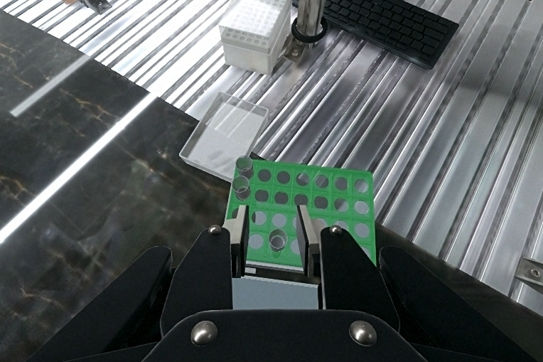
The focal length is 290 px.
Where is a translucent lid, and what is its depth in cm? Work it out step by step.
Location: (219, 128)
Edges: (204, 170), (247, 101)
Apparent size = sqrt((247 - 204)**2 + (170 - 101)**2) = 81 px
Actual size ~ 11.9 cm
Distance from the camera = focal length * actual size / apparent size = 290 * 11.9 / 81 = 42.6 cm
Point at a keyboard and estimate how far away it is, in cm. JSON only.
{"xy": [377, 10], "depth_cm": 49.8}
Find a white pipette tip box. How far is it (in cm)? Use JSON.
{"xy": [264, 20], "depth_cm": 40.9}
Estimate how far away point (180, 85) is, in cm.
46.3
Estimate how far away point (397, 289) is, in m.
0.09
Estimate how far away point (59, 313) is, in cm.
32.7
